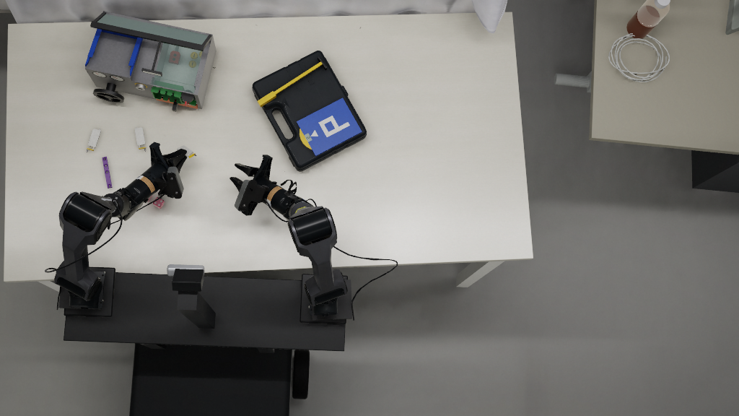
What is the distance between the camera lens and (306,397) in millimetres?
3206

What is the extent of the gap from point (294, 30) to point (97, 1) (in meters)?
0.528

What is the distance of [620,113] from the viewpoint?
109.52 inches

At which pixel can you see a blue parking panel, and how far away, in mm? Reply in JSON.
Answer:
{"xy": [339, 121], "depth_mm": 2653}

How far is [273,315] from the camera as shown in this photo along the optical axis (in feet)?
8.498

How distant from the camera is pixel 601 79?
2.797 m

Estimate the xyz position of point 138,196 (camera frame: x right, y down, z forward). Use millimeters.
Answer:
(-566, -29, 2455)

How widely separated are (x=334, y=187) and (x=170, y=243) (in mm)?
457

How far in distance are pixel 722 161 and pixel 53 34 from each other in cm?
212.7

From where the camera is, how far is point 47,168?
8.658 feet

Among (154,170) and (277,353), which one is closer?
(154,170)

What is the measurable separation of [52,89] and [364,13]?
87.0 cm

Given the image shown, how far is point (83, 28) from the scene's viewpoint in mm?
2721

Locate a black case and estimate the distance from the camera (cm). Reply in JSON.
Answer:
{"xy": [304, 92], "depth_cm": 266.8}

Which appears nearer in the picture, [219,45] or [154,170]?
[154,170]

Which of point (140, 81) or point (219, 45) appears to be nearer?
point (140, 81)

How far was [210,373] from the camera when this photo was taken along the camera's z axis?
277.9cm

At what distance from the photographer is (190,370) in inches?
109.33

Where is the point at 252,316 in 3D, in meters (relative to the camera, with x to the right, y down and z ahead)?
(-0.301, 0.281, 2.586)

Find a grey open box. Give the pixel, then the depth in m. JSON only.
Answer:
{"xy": [129, 64], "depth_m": 2.550}
